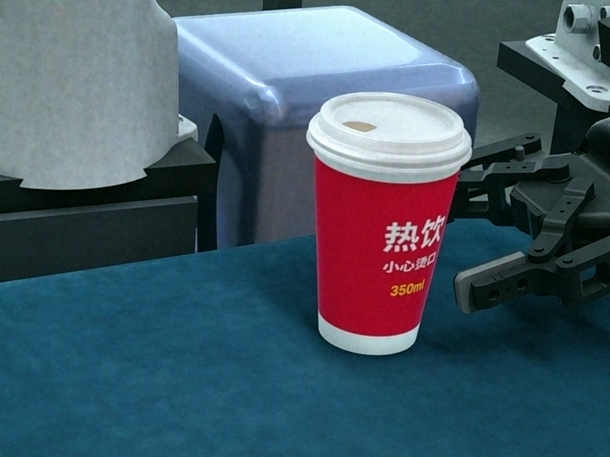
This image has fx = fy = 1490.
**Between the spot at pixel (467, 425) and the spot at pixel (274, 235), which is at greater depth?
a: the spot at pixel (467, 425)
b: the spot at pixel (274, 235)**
b

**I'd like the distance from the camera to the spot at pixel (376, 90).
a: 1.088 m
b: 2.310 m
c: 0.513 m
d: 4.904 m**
a

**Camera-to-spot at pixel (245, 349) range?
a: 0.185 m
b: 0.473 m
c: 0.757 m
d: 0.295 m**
c

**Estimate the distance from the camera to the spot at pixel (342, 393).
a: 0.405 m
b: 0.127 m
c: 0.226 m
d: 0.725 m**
d

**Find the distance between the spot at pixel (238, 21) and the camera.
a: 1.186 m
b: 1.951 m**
a

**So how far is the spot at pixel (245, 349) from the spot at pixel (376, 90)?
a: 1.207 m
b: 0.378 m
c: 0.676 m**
b

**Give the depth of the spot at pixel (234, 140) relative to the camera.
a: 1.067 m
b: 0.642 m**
a

